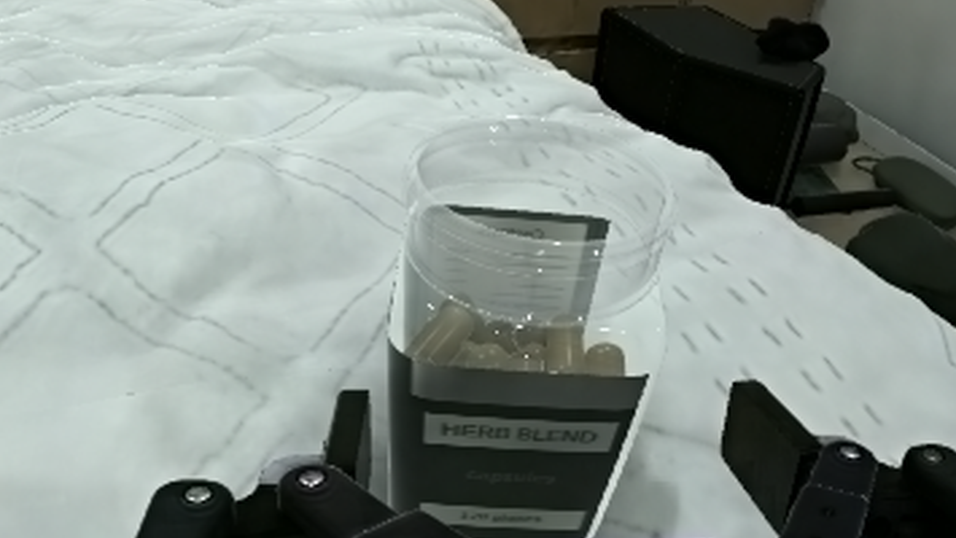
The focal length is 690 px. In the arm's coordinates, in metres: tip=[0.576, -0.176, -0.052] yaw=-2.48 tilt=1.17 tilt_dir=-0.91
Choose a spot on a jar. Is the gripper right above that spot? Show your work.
Jar: pixel (556, 203)
Going straight down, the gripper lands at: (536, 446)
Error right in the image ≈ 0.007 m
Error up in the image ≈ 0.053 m
Image right, in the arm's axes = (cos(yaw), sin(yaw)) = (cos(-2.48), sin(-2.48)) = (-0.789, -0.614)
Image up, in the arm's axes = (-sin(yaw), cos(yaw)) = (0.614, -0.789)
Move = error right × image right + error up × image up = 0.007 × (-0.789, -0.614) + 0.053 × (0.614, -0.789) = (0.027, -0.046) m
Target = tip + move = (0.576, -0.176) + (0.027, -0.046) = (0.603, -0.222) m
Length of the move = √(0.027² + (-0.046)²) = 0.053 m
Lined up (within 0.02 m)? 0.053 ≥ 0.02, so no
